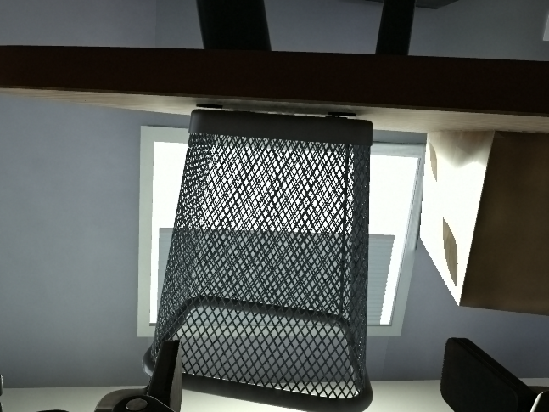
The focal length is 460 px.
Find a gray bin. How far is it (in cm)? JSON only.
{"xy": [325, 125], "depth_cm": 16.6}
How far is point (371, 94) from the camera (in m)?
0.14
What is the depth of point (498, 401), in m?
0.12
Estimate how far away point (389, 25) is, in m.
0.44
